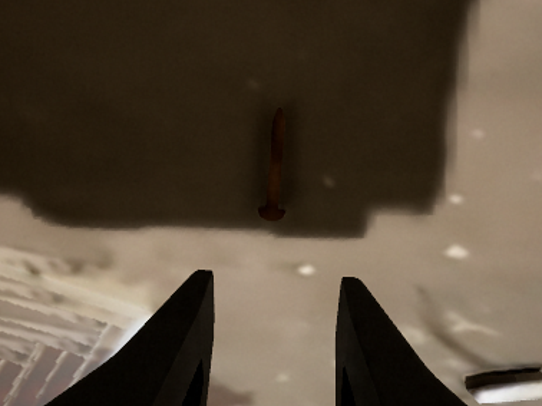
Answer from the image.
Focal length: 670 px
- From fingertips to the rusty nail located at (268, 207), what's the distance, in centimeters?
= 3
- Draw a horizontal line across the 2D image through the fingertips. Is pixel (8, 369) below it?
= yes
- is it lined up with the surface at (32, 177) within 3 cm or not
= no
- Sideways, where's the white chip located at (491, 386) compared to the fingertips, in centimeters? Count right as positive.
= +5
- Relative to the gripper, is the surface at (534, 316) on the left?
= no
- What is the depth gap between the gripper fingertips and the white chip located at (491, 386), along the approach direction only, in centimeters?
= 3
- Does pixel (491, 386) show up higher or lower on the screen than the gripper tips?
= lower
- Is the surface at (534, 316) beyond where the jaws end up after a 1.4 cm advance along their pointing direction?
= yes
